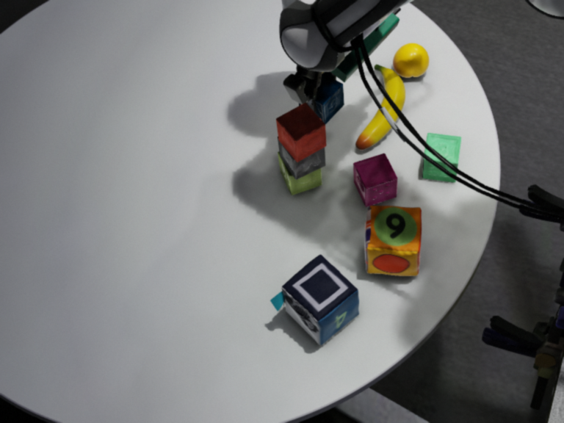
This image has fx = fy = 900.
1. depth of the spot at pixel <349, 53>
Write numbers in words.
one hundred twenty-eight centimetres
2. is the yellow fruit near <407, 56> nearer to camera compared to the orange block near <383, 253>
no
3. The spot at pixel <532, 59> and the pink cube near <369, 179>: which is further from the camera?
the spot at pixel <532, 59>
4. What's the distance to the spot at pixel <139, 363> from the camera position? Write numbers in words.
one hundred thirty centimetres
5. I need to know: is the yellow banana near <379, 120> over 300 centimetres from the camera?
no
6. From where this photo was taken, how far away is the spot at pixel <46, 53>? Write numbers in words.
one hundred sixty-seven centimetres
7. How far does the camera sit from the spot at pixel <72, 98>? Write numbers in words.
one hundred sixty centimetres
8. What's the z-distance of the spot at pixel <451, 328> from the camera? Write numbers in words.
two hundred nine centimetres
